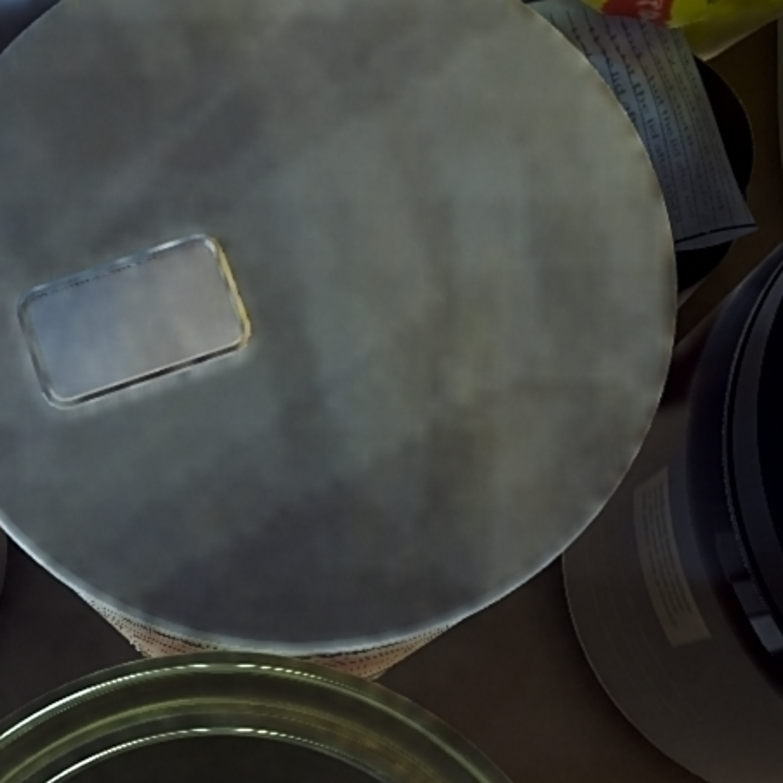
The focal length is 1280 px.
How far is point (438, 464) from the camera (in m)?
0.133
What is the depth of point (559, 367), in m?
0.136
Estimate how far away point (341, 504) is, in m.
0.133
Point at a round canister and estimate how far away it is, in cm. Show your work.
Pixel: (193, 367)
Edge pixels: (27, 27), (557, 556)
Size in pixels = √((557 − 27)² + (556 − 27)²) = 749 px
Actual size ≈ 8.2 cm
Distance = focal length × actual size / size in pixels = 1280 × 8.2 / 749 = 14.0 cm
